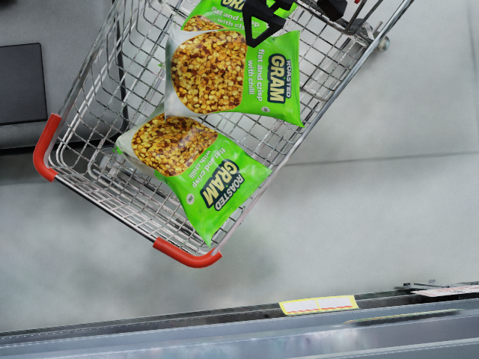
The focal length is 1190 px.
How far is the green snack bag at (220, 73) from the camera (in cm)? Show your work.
Real size ~ 22.2 cm
Opposite edges: (166, 72), (299, 76)
Size in the image = sqrt((299 - 166)**2 + (76 - 72)**2) = 133 px
Depth = focal length * real size / size in the image = 1190 * 22.2 / 133 = 198.6 cm
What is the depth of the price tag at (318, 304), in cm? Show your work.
Real size ~ 10.3 cm
Opposite edges: (281, 308), (355, 301)
Size in the image = sqrt((355 - 281)**2 + (308 - 301)**2) = 74 px
Depth = focal length * real size / size in the image = 1190 * 10.3 / 74 = 165.6 cm
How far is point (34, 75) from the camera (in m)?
2.242
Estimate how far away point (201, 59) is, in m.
1.894
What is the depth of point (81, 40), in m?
2.257
